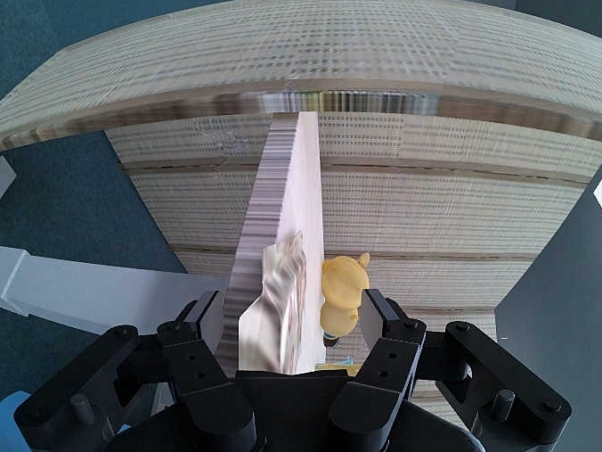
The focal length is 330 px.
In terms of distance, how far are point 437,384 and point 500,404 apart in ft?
0.143

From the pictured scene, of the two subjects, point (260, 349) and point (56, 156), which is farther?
point (56, 156)

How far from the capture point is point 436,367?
99 mm

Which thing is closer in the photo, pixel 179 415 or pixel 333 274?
pixel 179 415

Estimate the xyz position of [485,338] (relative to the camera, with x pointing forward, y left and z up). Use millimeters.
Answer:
(91, -61, -37)

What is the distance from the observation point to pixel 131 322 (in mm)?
273

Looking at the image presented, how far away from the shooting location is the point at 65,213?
0.791 meters

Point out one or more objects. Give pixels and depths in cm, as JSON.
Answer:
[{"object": "yellow plush toy", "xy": [338, 280], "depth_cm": 69.8}]

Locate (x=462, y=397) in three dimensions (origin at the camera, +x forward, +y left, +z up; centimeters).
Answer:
(8.9, -5.5, -5.7)

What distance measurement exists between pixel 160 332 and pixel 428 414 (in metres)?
0.086

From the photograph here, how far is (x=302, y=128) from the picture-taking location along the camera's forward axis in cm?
31.5

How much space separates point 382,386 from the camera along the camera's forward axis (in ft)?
0.217

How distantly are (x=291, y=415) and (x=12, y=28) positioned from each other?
0.993 meters

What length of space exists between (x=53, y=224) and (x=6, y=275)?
1.760ft

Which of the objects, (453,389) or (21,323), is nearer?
(453,389)

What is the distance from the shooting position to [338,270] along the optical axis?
0.708 metres

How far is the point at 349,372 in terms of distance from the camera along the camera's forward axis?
2.117 feet

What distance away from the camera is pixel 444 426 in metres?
0.057
